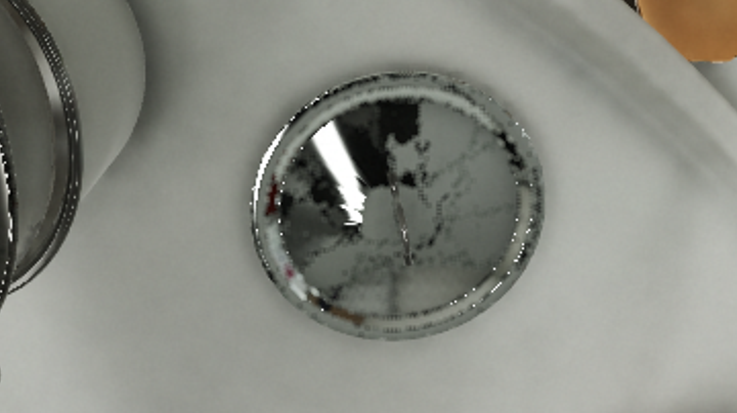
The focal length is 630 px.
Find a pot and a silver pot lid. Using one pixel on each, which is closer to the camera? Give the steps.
Pot: at (103, 105), depth ≈ 14.8 cm
Silver pot lid: at (387, 238), depth ≈ 20.8 cm
Depths: 14.8 < 20.8
Answer: pot
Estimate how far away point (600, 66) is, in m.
0.167
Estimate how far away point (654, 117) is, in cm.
17.6
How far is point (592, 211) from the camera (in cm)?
20.2
